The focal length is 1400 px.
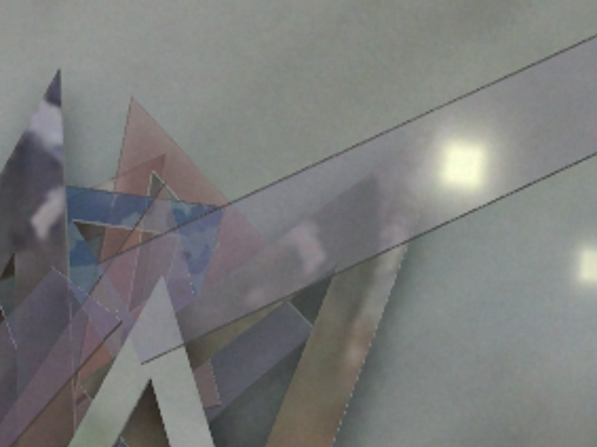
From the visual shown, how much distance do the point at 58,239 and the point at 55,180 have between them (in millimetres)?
19

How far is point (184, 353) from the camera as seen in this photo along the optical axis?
0.36 m

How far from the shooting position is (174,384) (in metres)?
0.36

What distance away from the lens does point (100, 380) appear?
368mm

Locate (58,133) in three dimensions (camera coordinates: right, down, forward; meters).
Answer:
(-0.071, -0.027, 0.413)

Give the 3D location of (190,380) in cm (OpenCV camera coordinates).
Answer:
(-2.8, 4.1, 36.1)

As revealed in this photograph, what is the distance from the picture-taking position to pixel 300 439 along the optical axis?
362mm

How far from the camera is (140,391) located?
0.36 m

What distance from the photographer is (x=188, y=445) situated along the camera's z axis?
35.6cm

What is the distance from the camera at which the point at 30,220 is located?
40.1 cm

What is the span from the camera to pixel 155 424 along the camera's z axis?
0.36 metres
